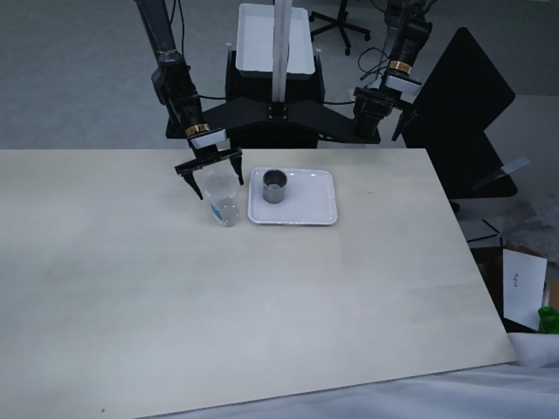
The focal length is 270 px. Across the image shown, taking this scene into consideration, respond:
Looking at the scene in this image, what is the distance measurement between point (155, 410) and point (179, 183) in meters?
0.550

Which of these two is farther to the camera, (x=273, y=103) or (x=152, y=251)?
(x=273, y=103)

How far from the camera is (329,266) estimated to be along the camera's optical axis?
734 mm

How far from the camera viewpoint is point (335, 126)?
94.0 cm

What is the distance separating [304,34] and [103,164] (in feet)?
3.172

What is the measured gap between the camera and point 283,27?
69.3 cm

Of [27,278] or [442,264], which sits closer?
[27,278]

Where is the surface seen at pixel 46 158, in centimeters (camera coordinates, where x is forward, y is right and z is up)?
(83.8, -67.2, 14.9)

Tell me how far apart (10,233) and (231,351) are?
2.059 feet

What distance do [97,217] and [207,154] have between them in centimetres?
36.9

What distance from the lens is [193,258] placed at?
722mm

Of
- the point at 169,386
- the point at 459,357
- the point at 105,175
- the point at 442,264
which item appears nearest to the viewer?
the point at 169,386

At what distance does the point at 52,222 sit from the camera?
74.5cm

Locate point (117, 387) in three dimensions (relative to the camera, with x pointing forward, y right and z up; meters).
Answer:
(0.583, -0.330, -0.365)

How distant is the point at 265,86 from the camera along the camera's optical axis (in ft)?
3.427

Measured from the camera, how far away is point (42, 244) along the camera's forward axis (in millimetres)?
715

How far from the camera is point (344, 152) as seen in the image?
93.6 centimetres
